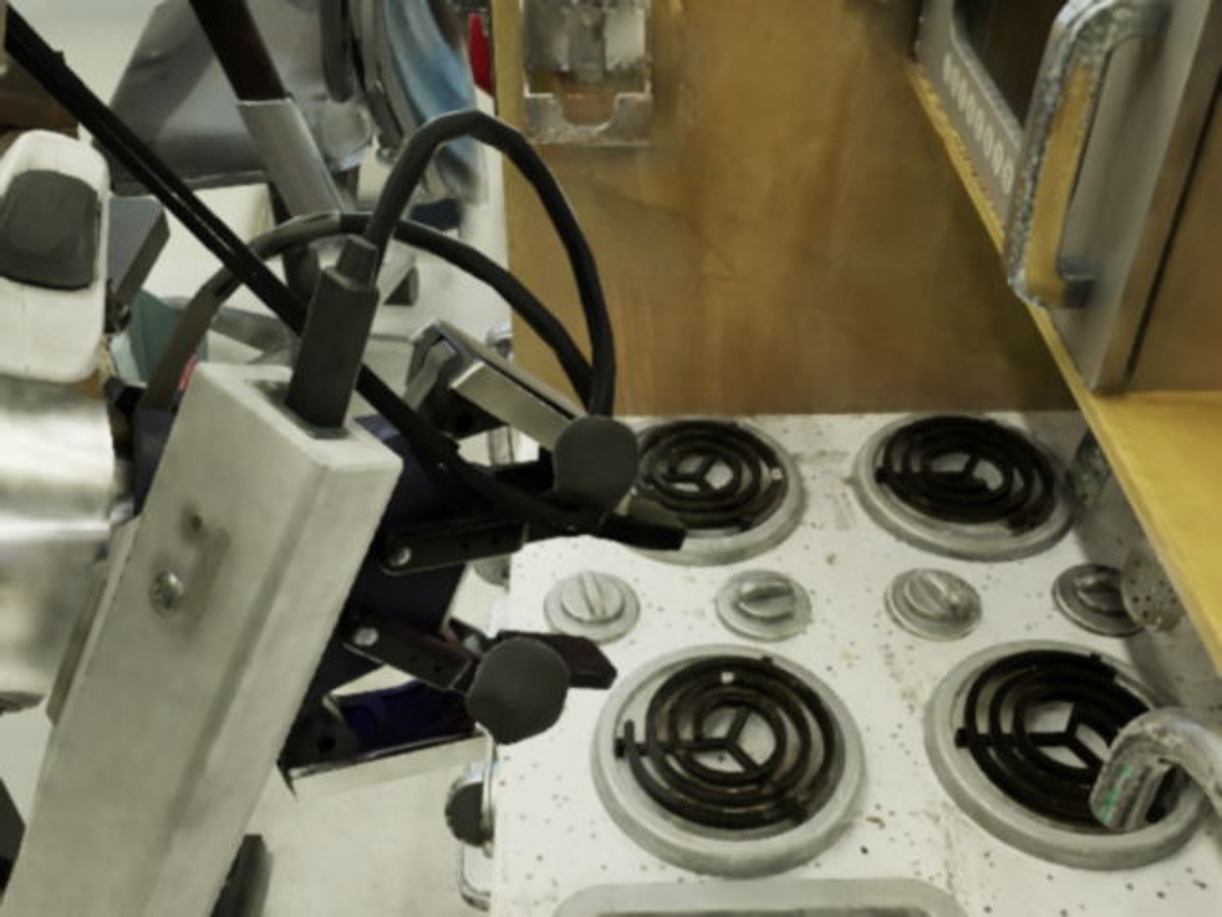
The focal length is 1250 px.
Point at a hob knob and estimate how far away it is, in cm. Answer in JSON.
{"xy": [948, 604], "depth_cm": 67.7}
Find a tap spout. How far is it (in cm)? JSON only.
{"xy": [1119, 803], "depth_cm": 43.8}
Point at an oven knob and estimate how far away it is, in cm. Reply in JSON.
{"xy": [474, 830], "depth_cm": 65.7}
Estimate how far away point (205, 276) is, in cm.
208.7
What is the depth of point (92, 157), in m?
0.292
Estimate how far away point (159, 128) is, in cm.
129.7
